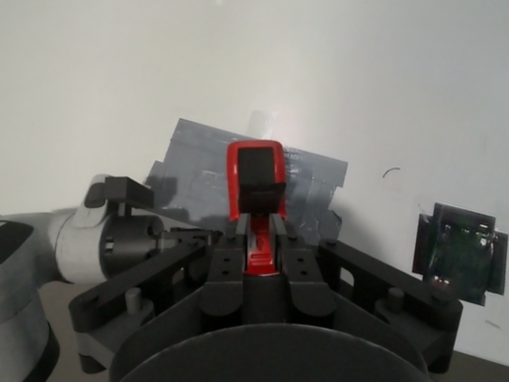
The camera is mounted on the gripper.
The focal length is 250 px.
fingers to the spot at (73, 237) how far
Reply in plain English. The gap between the jaw tips and the spot at (73, 237) is about 23.4 centimetres.
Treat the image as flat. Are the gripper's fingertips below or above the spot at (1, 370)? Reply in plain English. The gripper's fingertips appear above the spot at (1, 370) in the image.
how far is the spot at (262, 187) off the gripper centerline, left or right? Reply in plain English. I need to move sideways to line up with the spot at (262, 187), and the move is 0.4 centimetres right.
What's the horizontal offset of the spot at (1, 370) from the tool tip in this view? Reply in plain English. The left/right displacement of the spot at (1, 370) relative to the tool tip is 22.8 centimetres left.
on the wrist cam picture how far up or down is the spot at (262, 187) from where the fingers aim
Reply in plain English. For the arm to point straight at the spot at (262, 187), its up/down shift in the gripper's own frame is 0.8 centimetres up.
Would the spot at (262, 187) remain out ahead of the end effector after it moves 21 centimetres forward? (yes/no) No
